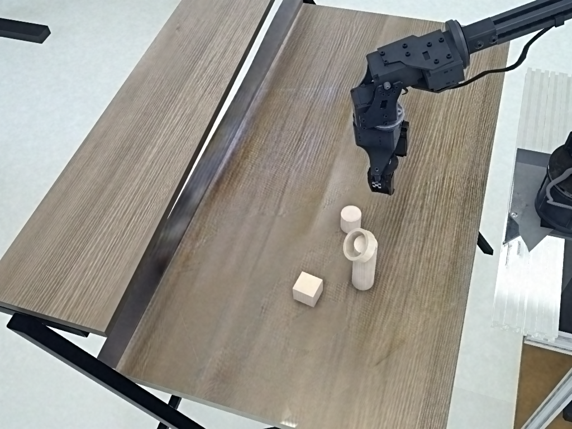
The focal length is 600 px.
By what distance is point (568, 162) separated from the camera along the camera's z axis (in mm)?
788

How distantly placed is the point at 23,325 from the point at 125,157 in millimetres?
247

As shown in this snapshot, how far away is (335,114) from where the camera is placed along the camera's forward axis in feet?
3.287

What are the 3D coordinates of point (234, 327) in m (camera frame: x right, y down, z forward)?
(-0.067, 0.148, 0.781)

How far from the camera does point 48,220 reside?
28.94 inches

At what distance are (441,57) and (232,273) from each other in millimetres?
416

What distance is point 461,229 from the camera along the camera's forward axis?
33.46 inches

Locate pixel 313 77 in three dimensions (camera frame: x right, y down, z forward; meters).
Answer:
(0.048, -0.243, 1.060)

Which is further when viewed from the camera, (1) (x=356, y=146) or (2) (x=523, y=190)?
(1) (x=356, y=146)

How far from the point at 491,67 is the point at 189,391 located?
742 millimetres

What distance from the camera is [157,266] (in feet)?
2.765

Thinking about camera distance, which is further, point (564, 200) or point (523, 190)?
point (523, 190)

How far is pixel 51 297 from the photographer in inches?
26.37

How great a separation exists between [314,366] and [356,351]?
0.056 metres

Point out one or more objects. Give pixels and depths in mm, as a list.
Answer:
- light wooden cube (307, 292): 773 mm
- short light wooden cylinder (349, 218): 837 mm
- light wooden ring (372, 246): 721 mm

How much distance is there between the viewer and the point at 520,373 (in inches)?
50.30

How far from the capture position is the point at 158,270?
83.9 centimetres

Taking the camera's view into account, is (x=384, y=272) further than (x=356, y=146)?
No
